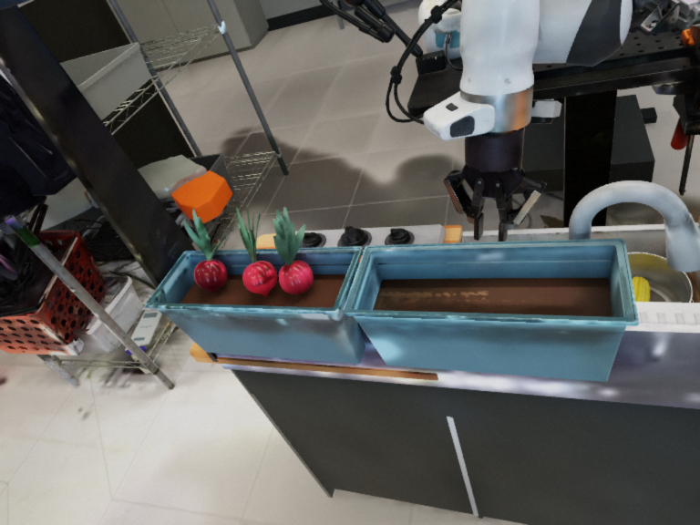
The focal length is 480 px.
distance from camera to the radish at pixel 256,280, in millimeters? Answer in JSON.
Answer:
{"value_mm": 569}
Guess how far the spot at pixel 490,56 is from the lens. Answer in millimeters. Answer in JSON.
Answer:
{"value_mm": 535}
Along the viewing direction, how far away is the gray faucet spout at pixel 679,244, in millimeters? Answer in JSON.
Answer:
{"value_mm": 441}
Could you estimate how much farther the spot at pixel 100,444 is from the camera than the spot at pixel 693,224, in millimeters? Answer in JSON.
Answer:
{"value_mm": 983}
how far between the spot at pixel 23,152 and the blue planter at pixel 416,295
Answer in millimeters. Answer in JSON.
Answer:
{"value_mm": 925}
